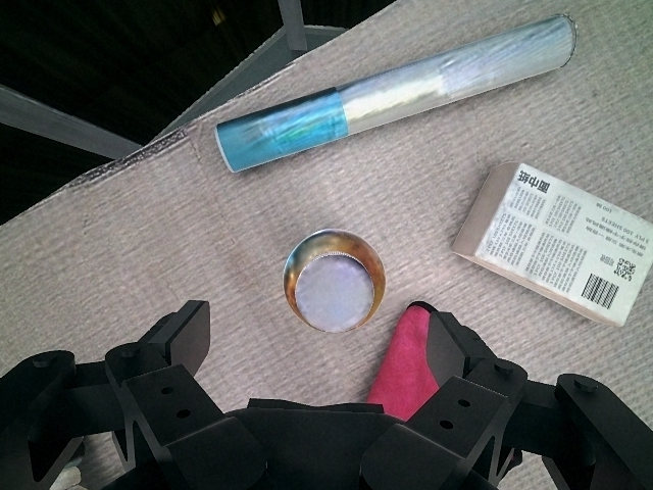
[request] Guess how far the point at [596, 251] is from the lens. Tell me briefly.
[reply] 30.5 centimeters or so.
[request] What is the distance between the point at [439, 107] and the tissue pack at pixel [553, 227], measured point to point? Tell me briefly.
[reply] Straight line: 14.6 centimeters.
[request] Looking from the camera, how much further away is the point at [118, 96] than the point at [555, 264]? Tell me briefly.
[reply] 40.5 centimeters.
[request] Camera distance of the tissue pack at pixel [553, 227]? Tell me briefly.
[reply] Depth: 30.3 centimeters.
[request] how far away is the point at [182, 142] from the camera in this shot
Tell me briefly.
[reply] Roughly 35.2 centimeters from the viewpoint.
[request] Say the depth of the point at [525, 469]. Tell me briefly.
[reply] Its depth is about 37.2 centimeters.
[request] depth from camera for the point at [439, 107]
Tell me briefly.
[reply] It's about 35.3 centimeters away.
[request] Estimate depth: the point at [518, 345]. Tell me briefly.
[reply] The camera is 36.6 centimeters from the point at [518, 345].
